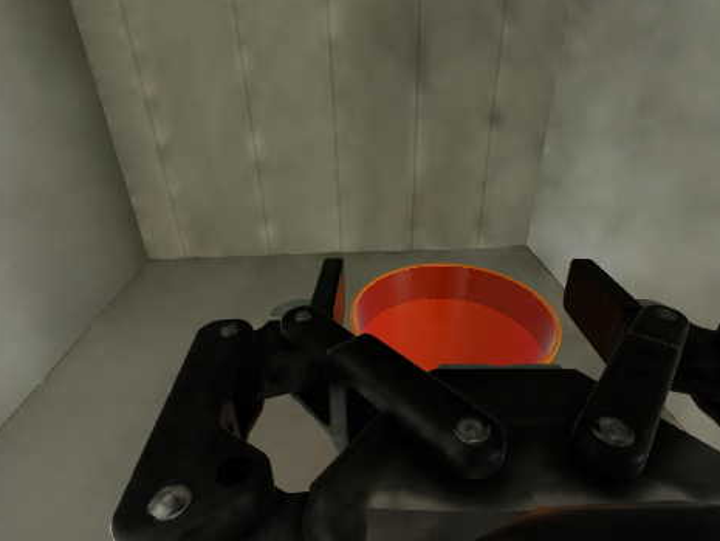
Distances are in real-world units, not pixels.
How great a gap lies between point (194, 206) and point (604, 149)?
1.039ft

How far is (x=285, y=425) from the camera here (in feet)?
0.722

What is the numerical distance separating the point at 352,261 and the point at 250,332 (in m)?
0.266

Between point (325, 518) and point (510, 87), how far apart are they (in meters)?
0.340

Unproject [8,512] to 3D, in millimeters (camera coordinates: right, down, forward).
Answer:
(-146, 101, 188)

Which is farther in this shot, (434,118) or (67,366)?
(434,118)

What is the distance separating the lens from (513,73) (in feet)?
1.052

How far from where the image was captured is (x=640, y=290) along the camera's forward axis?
9.25 inches

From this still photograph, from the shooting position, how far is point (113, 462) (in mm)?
206

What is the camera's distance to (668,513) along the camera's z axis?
38mm

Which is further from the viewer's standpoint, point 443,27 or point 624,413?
point 443,27

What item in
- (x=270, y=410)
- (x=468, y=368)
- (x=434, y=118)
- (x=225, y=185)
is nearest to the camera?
(x=468, y=368)

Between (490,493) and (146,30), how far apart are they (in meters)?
0.354

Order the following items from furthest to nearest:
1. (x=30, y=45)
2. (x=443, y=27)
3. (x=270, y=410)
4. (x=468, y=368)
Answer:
(x=443, y=27) > (x=30, y=45) > (x=270, y=410) > (x=468, y=368)

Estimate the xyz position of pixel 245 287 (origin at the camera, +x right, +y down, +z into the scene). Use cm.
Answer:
(-8.9, 1.3, 34.1)

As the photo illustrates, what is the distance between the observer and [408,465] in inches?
2.97

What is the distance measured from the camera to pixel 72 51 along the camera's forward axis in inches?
11.57

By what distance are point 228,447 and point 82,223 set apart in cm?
28.1

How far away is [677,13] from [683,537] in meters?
0.258

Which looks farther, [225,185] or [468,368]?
[225,185]

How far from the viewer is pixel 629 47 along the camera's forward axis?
235mm

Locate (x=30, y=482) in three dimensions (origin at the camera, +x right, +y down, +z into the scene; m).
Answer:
(-0.146, 0.094, 0.199)

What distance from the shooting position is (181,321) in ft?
0.996
